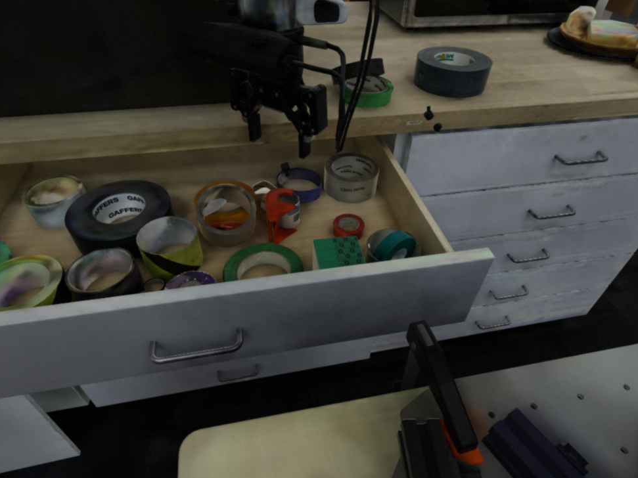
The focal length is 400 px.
**Is the narrow dark tape roll seen at (104,259) nearer to the point the photo was taken from than the red packing tape dispenser seen at (282,224)? Answer in JSON.**
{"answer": true}

**Does the camera see the grey tape roll seen at (432,67) from a shorter distance than pixel (623,286)? Answer in JSON.**
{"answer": true}

**How far from the grey tape roll seen at (432,67) is the red packing tape dispenser seen at (282,224), in millimetres? Answer in JSON.**
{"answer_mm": 393}

**If I'm looking through this camera, how far away is pixel (516,86), in millimetres? Answer in JSON.**
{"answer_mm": 782}

**Which one is closer to the lens, the drawer seen at (637,192) or pixel (152,441), in this image? Answer in JSON.**
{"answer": "drawer seen at (637,192)"}

